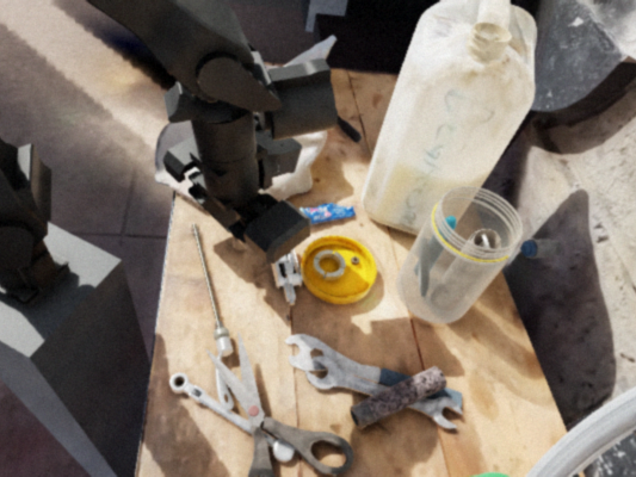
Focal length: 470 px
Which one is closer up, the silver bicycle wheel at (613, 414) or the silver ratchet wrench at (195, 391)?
silver bicycle wheel
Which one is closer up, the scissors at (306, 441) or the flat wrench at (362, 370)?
scissors
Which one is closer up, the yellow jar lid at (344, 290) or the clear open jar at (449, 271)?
clear open jar
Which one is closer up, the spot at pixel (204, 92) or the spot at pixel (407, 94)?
spot at pixel (204, 92)
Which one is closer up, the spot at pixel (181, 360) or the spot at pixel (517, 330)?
spot at pixel (181, 360)
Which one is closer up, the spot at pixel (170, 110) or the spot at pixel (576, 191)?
spot at pixel (170, 110)
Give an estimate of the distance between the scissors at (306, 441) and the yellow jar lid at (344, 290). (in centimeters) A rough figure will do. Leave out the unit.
18
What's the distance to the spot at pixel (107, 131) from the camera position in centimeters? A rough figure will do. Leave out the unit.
203
